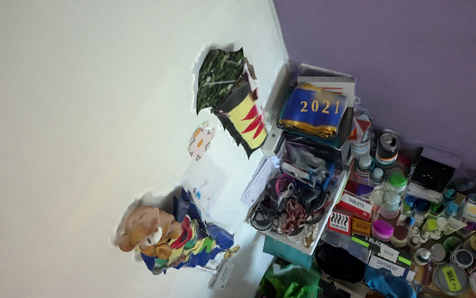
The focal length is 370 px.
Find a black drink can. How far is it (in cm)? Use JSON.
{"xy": [387, 154], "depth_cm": 104.9}
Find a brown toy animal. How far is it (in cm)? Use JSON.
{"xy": [155, 232], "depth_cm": 61.6}
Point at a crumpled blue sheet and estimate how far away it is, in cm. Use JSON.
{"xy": [403, 287], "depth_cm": 110.9}
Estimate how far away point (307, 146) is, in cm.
106.4
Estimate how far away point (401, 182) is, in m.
1.109
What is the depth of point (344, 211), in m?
1.213
